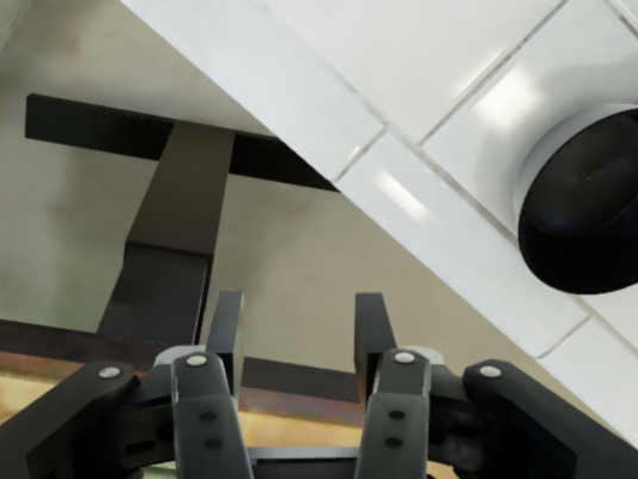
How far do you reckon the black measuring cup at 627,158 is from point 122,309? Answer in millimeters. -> 494 millimeters.
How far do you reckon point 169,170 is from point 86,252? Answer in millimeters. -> 424 millimeters.
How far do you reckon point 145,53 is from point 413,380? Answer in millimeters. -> 1166 millimeters.
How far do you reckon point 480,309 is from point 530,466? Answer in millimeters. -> 257 millimeters.
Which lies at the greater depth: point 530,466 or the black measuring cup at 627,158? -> The black measuring cup at 627,158.
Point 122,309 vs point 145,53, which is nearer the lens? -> Point 122,309.
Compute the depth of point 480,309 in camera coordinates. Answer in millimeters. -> 404 millimeters.
